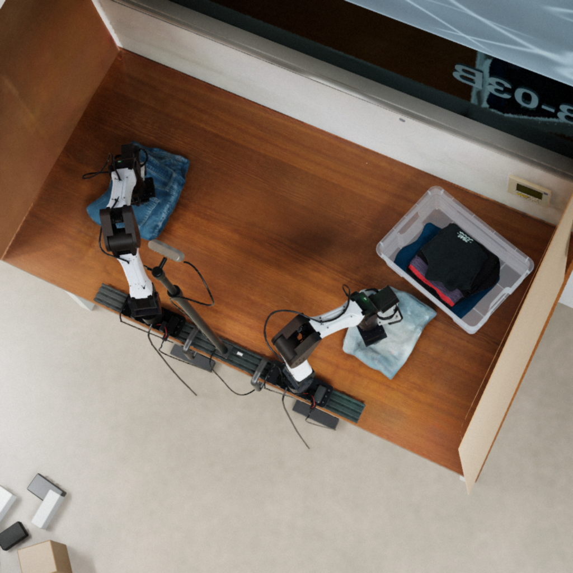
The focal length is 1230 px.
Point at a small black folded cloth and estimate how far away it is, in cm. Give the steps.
Location: (449, 268)
Endpoints: (430, 240), (472, 281)
Span in pixels = sqrt((472 - 430)^2 + (281 - 240)^2) = 59 px
True span: about 17.2 cm
Depth = focal length * true span / span in pixels = 1230 * 17.2 / 59 = 358.6 cm
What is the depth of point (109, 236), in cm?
341.1
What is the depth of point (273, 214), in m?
3.819
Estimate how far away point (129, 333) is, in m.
4.550
